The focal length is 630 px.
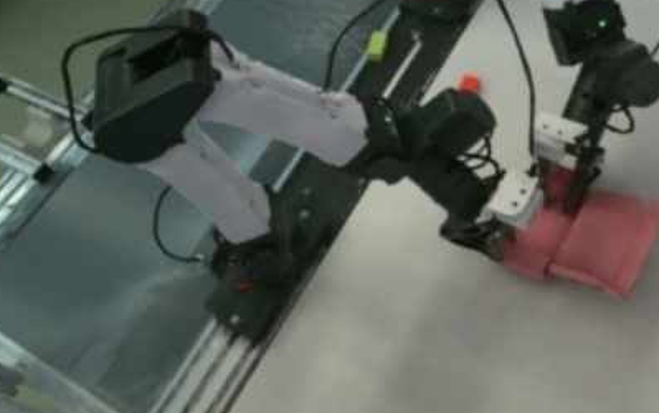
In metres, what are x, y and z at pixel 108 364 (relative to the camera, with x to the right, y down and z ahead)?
(-0.302, 0.215, 0.901)

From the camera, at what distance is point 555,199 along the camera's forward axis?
870 millimetres

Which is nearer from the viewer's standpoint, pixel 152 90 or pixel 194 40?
pixel 152 90

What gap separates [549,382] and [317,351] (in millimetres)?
293

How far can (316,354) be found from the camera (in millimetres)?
840

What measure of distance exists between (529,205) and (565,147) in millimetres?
108

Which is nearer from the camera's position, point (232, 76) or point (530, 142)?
point (232, 76)

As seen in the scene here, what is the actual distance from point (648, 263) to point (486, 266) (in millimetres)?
206

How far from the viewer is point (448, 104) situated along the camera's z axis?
26.03 inches

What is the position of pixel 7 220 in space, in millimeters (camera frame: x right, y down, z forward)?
(-529, 22, 1088)

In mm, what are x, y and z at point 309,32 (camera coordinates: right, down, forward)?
(-34, -316, 1142)

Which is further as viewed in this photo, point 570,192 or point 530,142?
point 570,192

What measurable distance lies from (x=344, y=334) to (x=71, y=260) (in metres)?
0.452

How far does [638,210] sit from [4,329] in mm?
903

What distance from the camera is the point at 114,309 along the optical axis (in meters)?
0.942

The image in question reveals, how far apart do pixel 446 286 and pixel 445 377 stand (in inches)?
4.75

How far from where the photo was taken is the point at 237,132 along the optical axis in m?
1.060

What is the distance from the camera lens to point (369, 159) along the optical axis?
2.190 feet

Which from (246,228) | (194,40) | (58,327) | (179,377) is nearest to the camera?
(194,40)

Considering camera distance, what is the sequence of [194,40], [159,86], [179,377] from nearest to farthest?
[159,86], [194,40], [179,377]

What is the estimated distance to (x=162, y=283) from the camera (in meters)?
0.946

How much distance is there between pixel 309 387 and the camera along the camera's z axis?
82.0 cm

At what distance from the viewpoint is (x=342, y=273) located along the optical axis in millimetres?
889
